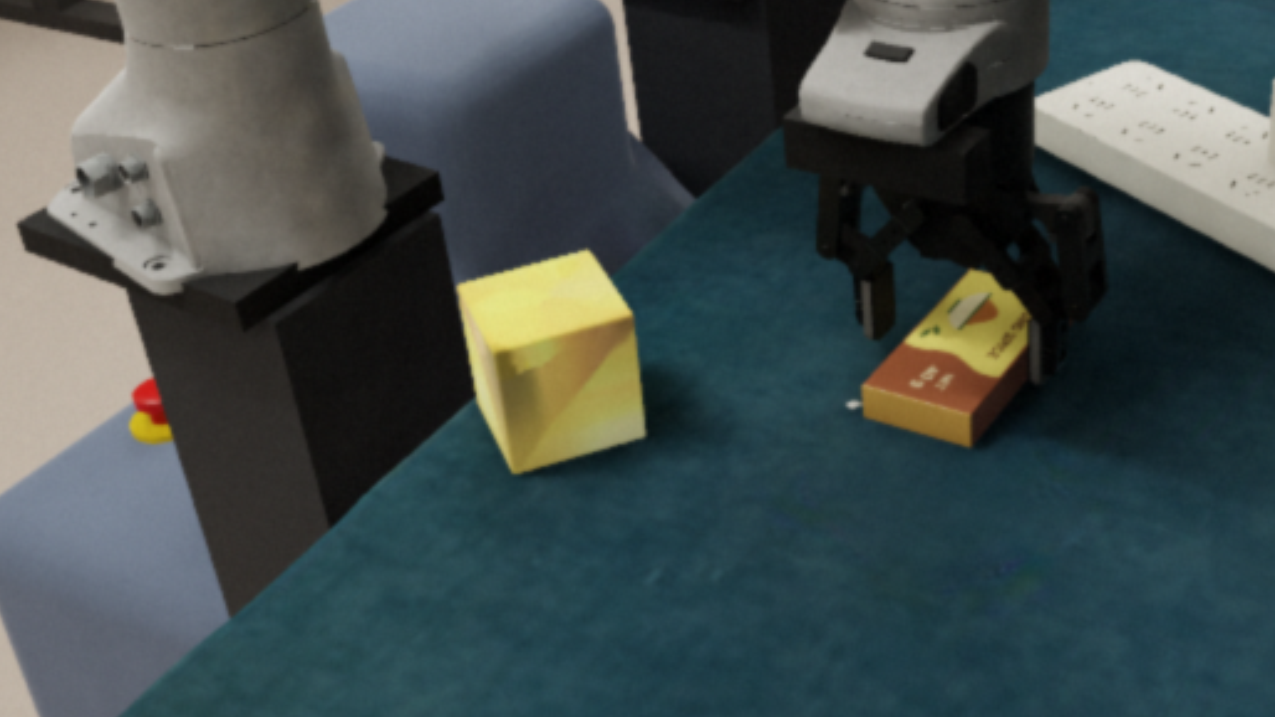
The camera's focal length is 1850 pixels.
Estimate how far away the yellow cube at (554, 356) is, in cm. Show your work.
Actual span ≈ 9.8 cm
Endpoints: (530, 265), (581, 453)
Span in the image = √((581 - 530)² + (453 - 265)²) = 195 px
Distance from the camera = focal length · actual span / span in the image = 1850 · 9.8 / 195 = 93.0 cm
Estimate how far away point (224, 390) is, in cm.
113.4
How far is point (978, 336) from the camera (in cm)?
94.0
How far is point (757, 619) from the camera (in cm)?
80.9
